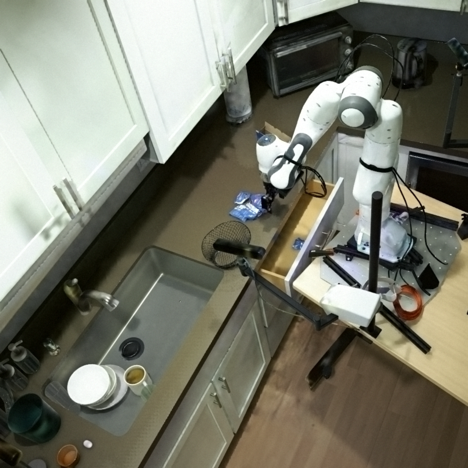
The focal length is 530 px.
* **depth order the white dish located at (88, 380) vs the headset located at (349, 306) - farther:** white dish
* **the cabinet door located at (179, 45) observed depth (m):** 1.8
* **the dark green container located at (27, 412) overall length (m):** 0.2
